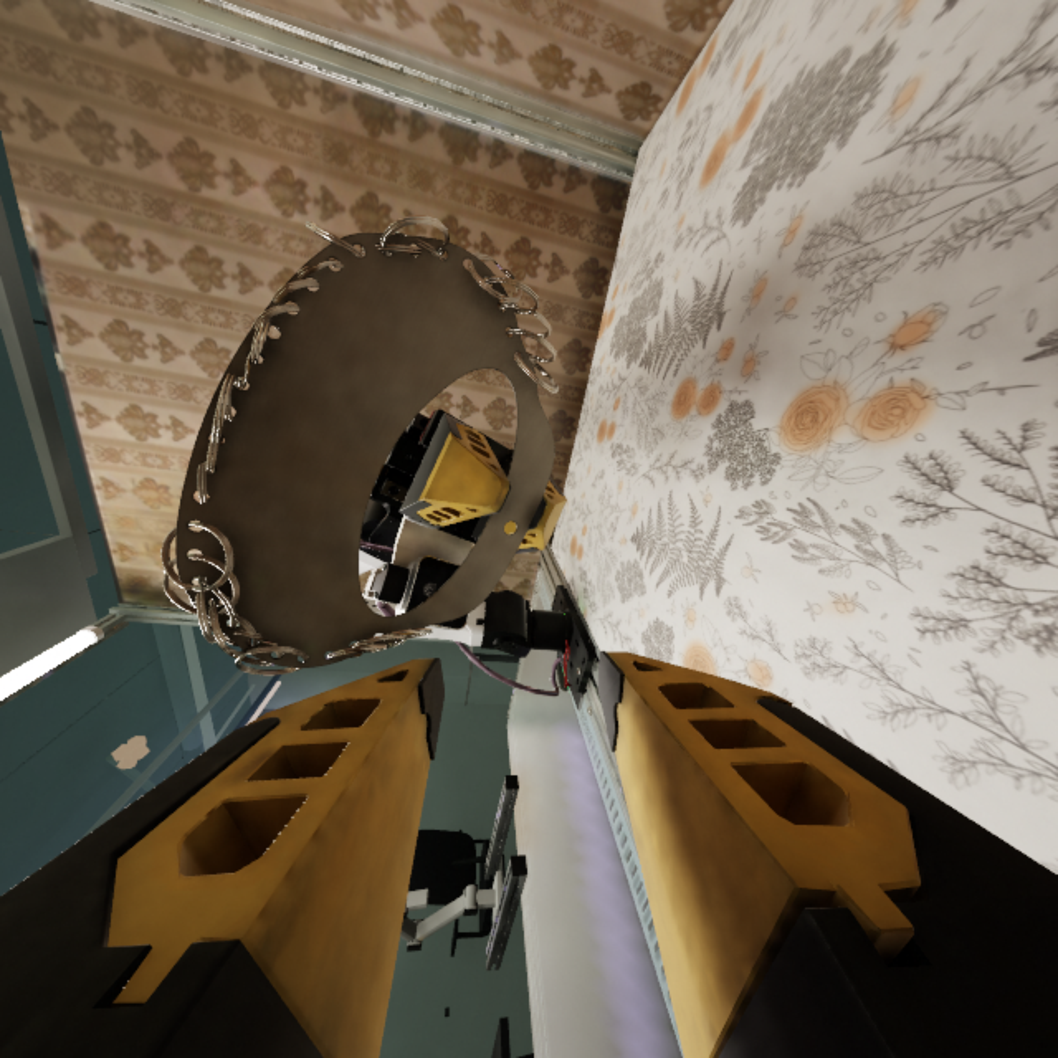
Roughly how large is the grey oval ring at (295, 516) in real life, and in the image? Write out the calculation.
Actual size ≈ 17.7 cm
Edges: (264, 674), (475, 253)
Size in pixels = √((475 − 264)² + (674 − 253)²) = 471 px
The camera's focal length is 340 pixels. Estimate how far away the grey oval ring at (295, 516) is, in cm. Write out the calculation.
Depth = focal length × actual size ÷ size in pixels = 340 × 17.7 ÷ 471 = 12.8 cm
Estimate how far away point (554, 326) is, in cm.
69.0
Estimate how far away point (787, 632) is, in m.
0.205
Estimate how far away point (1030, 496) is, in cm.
12.3
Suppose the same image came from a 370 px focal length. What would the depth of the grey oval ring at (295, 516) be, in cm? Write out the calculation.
Depth = focal length × actual size ÷ size in pixels = 370 × 17.7 ÷ 471 = 13.9 cm
